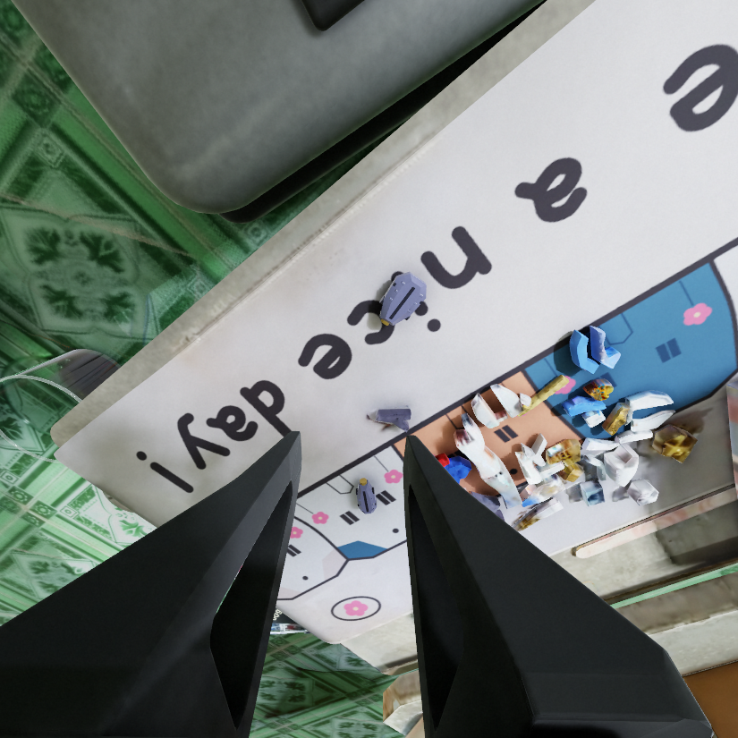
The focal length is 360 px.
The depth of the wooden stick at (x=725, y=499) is 24.9 cm.
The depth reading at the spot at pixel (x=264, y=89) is 18.2 cm.
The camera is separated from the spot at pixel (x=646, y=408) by 21.5 cm.
